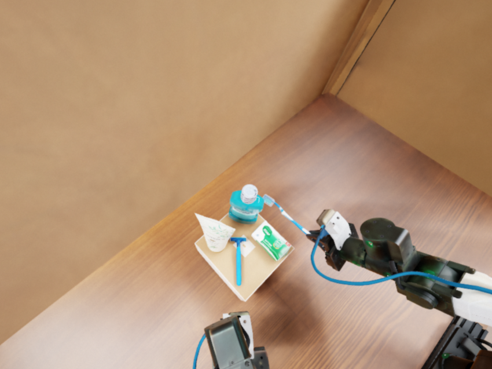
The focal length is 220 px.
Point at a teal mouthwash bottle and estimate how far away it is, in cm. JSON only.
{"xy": [244, 217], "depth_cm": 54.4}
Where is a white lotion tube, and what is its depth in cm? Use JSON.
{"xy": [219, 231], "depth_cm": 39.6}
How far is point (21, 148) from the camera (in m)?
0.271
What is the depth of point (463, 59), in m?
0.580
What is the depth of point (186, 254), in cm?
66.0
